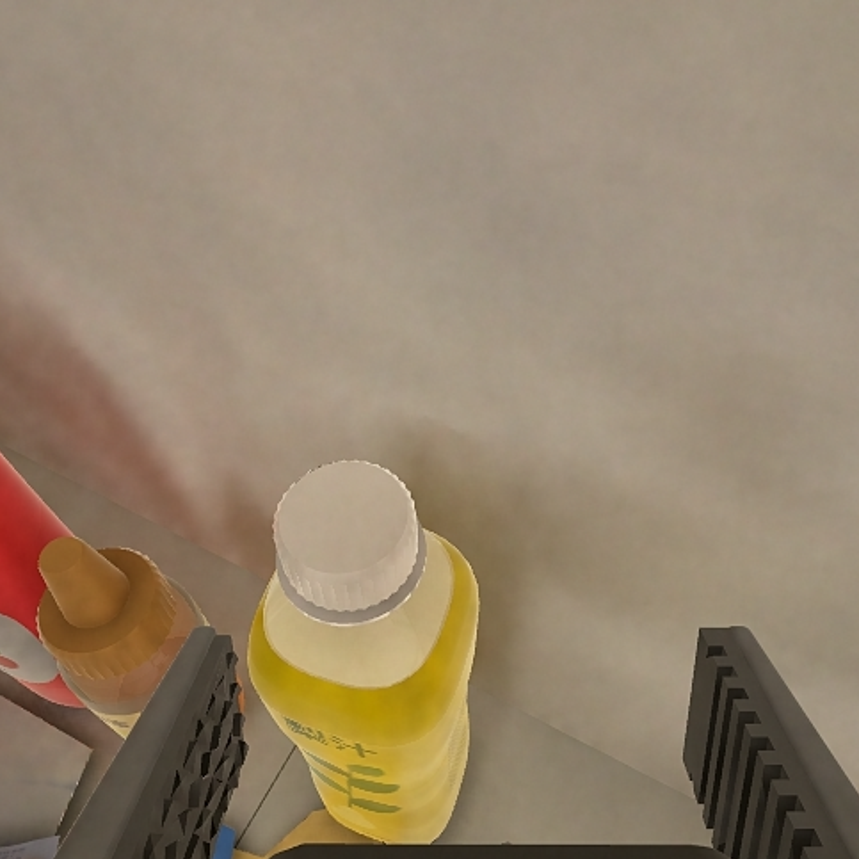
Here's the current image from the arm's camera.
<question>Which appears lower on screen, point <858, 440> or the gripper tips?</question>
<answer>the gripper tips</answer>
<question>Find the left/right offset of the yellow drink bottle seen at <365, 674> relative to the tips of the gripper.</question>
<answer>left by 2.3 centimetres</answer>
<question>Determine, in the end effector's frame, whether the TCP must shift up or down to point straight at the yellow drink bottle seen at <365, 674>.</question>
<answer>down</answer>
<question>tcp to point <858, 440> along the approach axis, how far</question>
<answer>4.2 centimetres</answer>
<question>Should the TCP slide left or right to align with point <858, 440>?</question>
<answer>right</answer>
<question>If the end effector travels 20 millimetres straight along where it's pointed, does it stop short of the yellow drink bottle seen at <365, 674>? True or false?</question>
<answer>true</answer>
